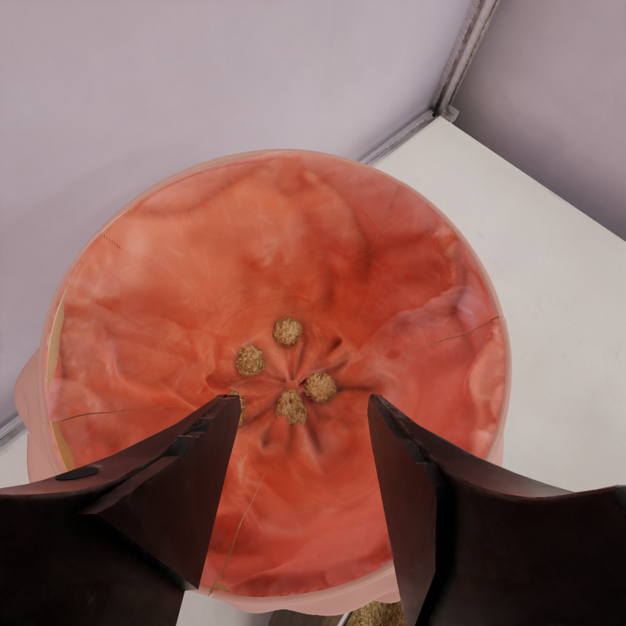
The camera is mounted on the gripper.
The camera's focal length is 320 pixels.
Operator: Where along the depth axis is the trash bin at (x=55, y=347), counting from the camera, in cm?
Robot: 16.1 centimeters
Operator: Is the distance from the camera to the spot at pixel (x=172, y=301) smaller than the distance from the camera to the spot at pixel (x=590, y=414)?
Robot: yes
Operator: Could you estimate how far the spot at pixel (x=237, y=346) is from the camera, in cm?
Robot: 38.0 centimeters
Operator: Please give distance of the spot at pixel (x=613, y=243) from the trash bin at (x=55, y=347). I need it in cm.
Robot: 70.5 centimeters
Operator: At what distance from the camera does the spot at pixel (x=132, y=412) appear, in cm?
Robot: 18.4 centimeters
Operator: Which one is less deep in the scene, the spot at pixel (x=266, y=29) or the spot at pixel (x=613, y=243)?
Robot: the spot at pixel (x=266, y=29)
